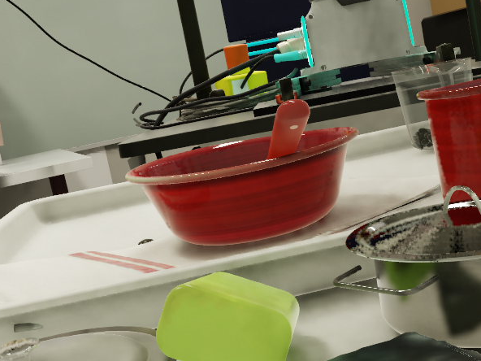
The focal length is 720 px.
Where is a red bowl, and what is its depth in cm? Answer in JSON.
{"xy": [225, 174], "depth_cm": 42.5}
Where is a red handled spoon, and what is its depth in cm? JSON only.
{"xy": [286, 143], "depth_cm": 41.8}
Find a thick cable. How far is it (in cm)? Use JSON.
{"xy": [172, 105], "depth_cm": 115.4}
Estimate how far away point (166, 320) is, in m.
0.228
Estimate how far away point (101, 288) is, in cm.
33.3
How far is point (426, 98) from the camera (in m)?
0.406
